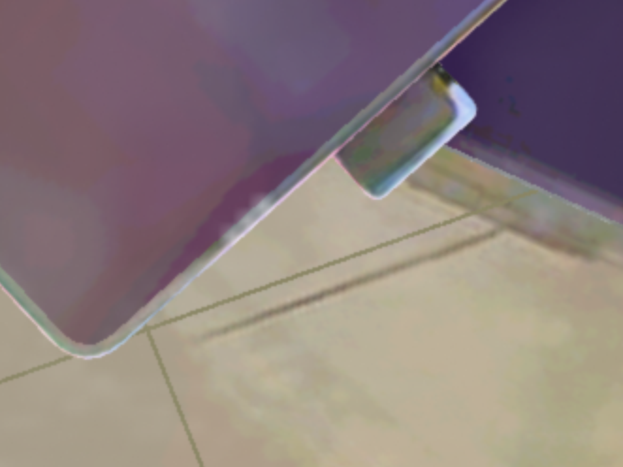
I'd like the distance from the camera to the surface at column 125, row 243.
Approximately 290 mm.
Please tell me the depth of the surface at column 87, row 113 as seen from the camera.
About 286 mm.
Please give distance of the surface at column 113, row 51 from the surface at column 433, row 108.
Looks like 65 mm.
Depth estimate for the surface at column 383, row 12, please.
283 mm or so.
Less than 600 mm between the lens and the surface at column 433, row 108?
Yes
please estimate depth for the surface at column 128, row 31
284 mm.
Give the depth of the surface at column 113, row 51 relative to the camera.
The surface at column 113, row 51 sits about 284 mm away.
please estimate depth for the surface at column 253, row 223
Estimated at 290 mm.
